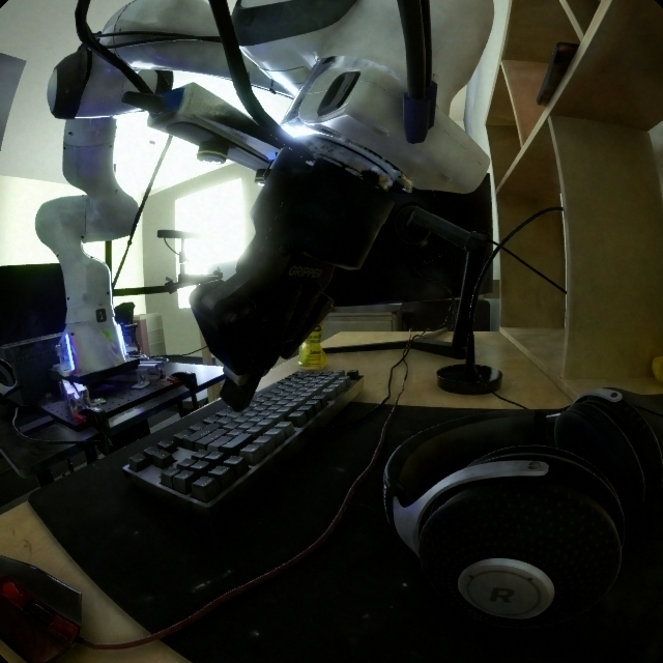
Query: The mouse cable at (231, 594) and the headphones at (496, 550): which of them is farther from the lens? Answer in a sentence.
Result: Ranking the mouse cable at (231, 594) and the headphones at (496, 550) by depth, the farther comes out as the mouse cable.
Query: Of the surface at (497, 508) and the black gooseneck stand at (457, 380), which lies nearer to the camera? Answer in a sentence.
Result: Between the surface at (497, 508) and the black gooseneck stand at (457, 380), the one that comes first in depth is the surface at (497, 508).
Query: What distance is the surface at (264, 144) from the camera at? Tell me briefly.
Result: The surface at (264, 144) is at a depth of 6.3 inches.
Query: Let me know the depth of the surface at (607, 391). Answer in a sentence.
Result: Looking through the camera, the surface at (607, 391) is about 6.5 inches away.
